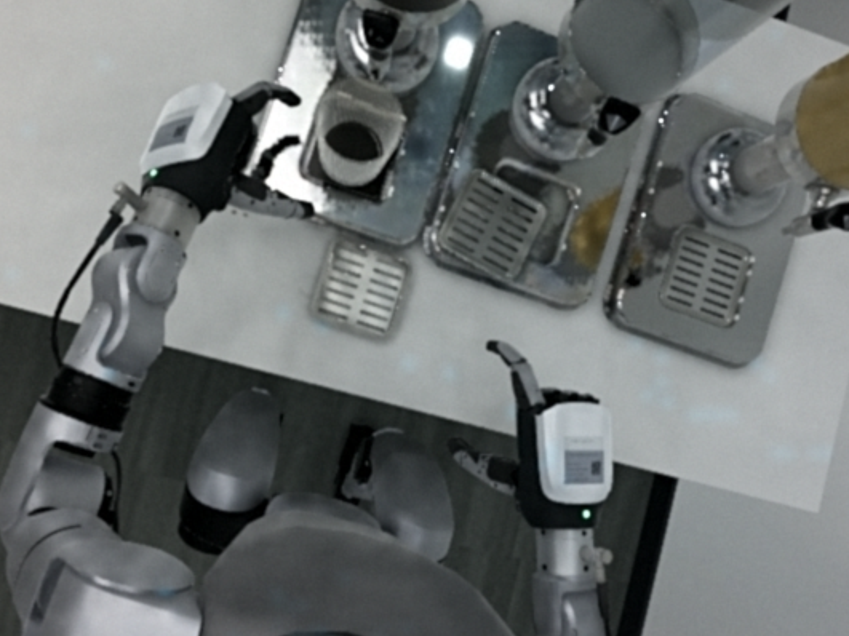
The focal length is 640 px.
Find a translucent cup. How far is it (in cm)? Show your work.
Location: (350, 119)
Edges: (359, 75), (359, 185)
Span in the image = 185 − 75 = 110 px
Real span ≈ 11.6 cm
Distance from the camera = focal length × real span ÷ span in the image = 640 × 11.6 ÷ 110 = 67.5 cm
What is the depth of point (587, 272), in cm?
75.7
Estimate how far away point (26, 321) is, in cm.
135.2
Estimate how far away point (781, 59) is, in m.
0.822
